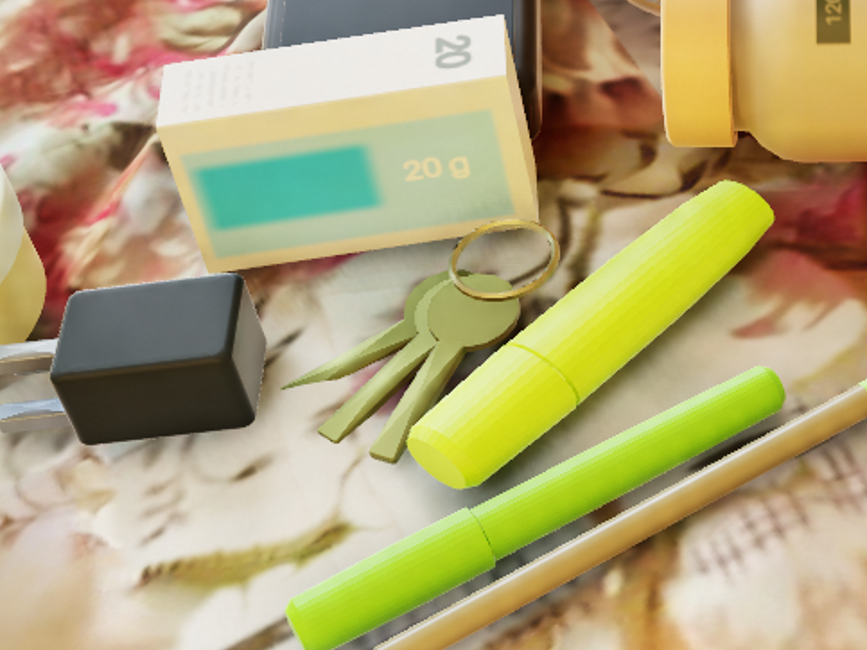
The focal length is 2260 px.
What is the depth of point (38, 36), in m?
0.61
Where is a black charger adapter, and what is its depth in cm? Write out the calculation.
Pixel: (106, 334)
Opposite edges: (120, 285), (138, 439)
Apparent size = sqrt((138 - 120)^2 + (439 - 285)^2) = 155 px
Real size: about 3.6 cm
Depth = focal length * real size / apparent size = 2260 * 3.6 / 155 = 52.5 cm
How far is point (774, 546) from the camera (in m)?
0.47
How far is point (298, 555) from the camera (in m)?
0.48
